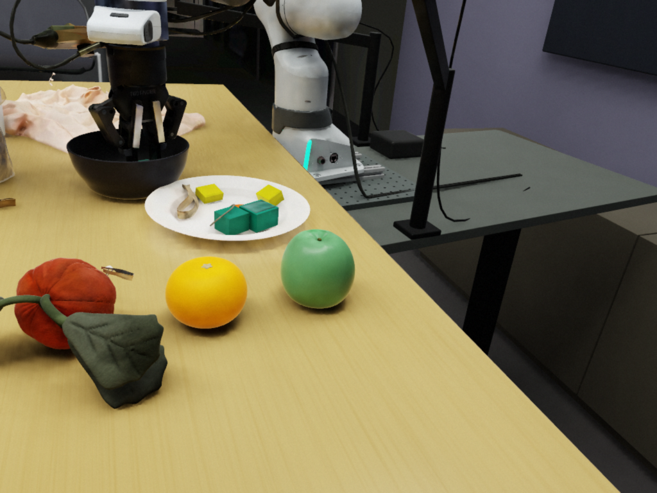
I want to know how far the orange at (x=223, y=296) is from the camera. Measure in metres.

About 0.484 m

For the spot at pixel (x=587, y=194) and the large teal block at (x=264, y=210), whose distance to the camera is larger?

The spot at pixel (x=587, y=194)

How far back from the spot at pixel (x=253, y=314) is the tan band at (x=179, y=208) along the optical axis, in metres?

About 0.193 m

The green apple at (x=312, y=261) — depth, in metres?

About 0.523 m

